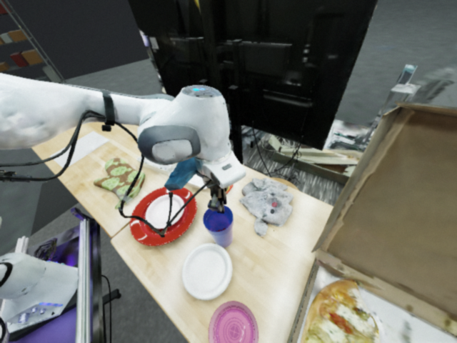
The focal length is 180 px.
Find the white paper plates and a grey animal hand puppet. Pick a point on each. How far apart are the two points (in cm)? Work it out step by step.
White paper plates: pixel (201, 275), depth ≈ 54.9 cm
Grey animal hand puppet: pixel (268, 197), depth ≈ 68.2 cm
Offset across the image ≈ 32.0 cm
Depth offset = 68.2 - 54.9 = 13.3 cm
Distance = sqrt(offset across the image^2 + depth offset^2) = sqrt(32.0^2 + 13.3^2) = 34.7 cm
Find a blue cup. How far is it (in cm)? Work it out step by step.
Location: (225, 237)
Opposite edges: (207, 230), (233, 224)
Size in pixels = sqrt((233 - 207)^2 + (230 - 224)^2) = 27 px
True size ≈ 7.7 cm
Distance from the camera = focal length * true size / size in pixels = 180 * 7.7 / 27 = 51.3 cm
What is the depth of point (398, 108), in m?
0.317
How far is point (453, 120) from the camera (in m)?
0.293
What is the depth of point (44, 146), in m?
1.147
